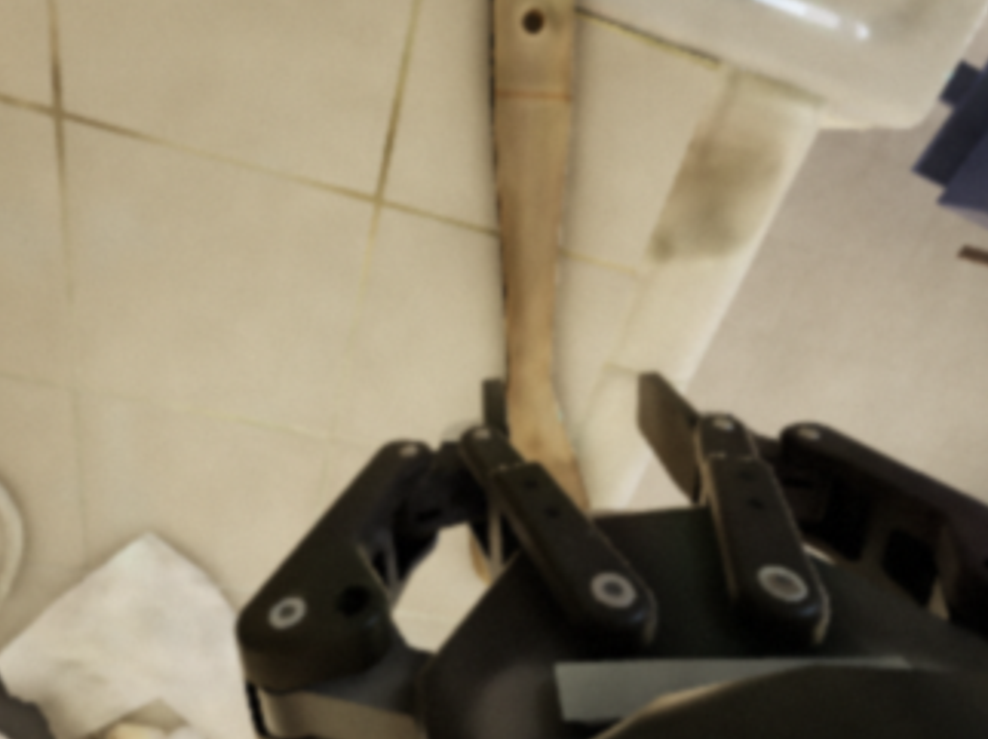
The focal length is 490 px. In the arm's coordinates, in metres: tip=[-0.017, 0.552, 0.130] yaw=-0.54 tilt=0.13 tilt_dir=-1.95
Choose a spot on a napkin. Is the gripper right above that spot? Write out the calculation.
Napkin: at (59, 660)
Where the gripper would land: (551, 353)
Gap right in the image ≈ -0.272 m
Gap up in the image ≈ -0.176 m
Image right, in the arm's axes = (cos(yaw), sin(yaw)) = (cos(-0.54), sin(-0.54)) = (0.858, -0.514)
Image up, in the arm's axes = (-sin(yaw), cos(yaw)) = (0.514, 0.858)
Move = gap right · image right + gap up · image up = -0.272 · (0.858, -0.514) + (-0.176) · (0.514, 0.858) = (-0.324, -0.011) m
Target = tip + move = (-0.017, 0.552) + (-0.324, -0.011) = (-0.341, 0.541) m
Length of the move = √((-0.324)² + (-0.011)²) = 0.324 m
Lined up (within 0.02 m)? 0.324 ≥ 0.02, so no
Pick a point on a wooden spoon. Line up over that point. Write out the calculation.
Wooden spoon: at (541, 93)
Where the gripper would land: (551, 353)
Gap right in the image ≈ -0.005 m
Gap up in the image ≈ 0.100 m
Image right, in the arm's axes = (cos(yaw), sin(yaw)) = (cos(-0.54), sin(-0.54)) = (0.858, -0.514)
Image up, in the arm's axes = (-sin(yaw), cos(yaw)) = (0.514, 0.858)
Move = gap right · image right + gap up · image up = -0.005 · (0.858, -0.514) + 0.100 · (0.514, 0.858) = (0.047, 0.088) m
Target = tip + move = (-0.017, 0.552) + (0.047, 0.088) = (0.030, 0.640) m
Length of the move = √(0.047² + 0.088²) = 0.100 m
Lined up before the move (within 0.02 m)? 0.100 ≥ 0.02, so no
